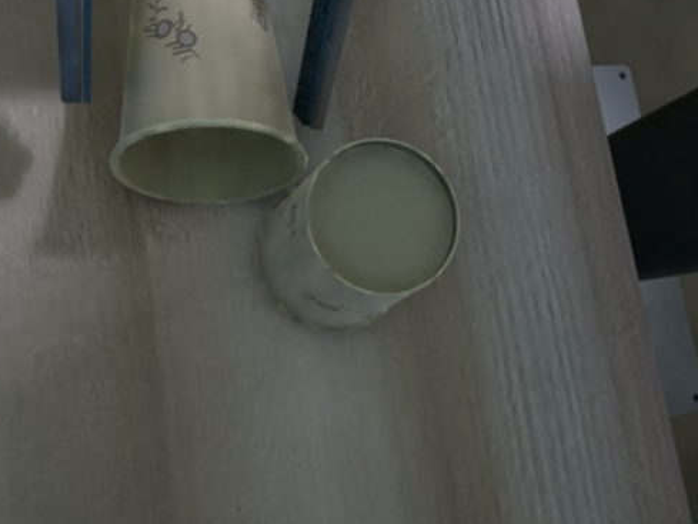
Query: For this image, determine the depth of the beige paper cup located at (193, 77). Report lengths in centimeters. Number only.
Result: 18.8
Query: Along the optical axis, what's the offset from the spot at pixel (309, 284) to the spot at pixel (628, 219) in centimeters? Number only.
Result: 28.3
Query: the depth at the spot at pixel (655, 163) in centimeters? Number only.
Result: 44.4
Query: what is distance of the spot at pixel (340, 226) to the camera
Report lengths in centimeters. Number only.
Result: 18.0
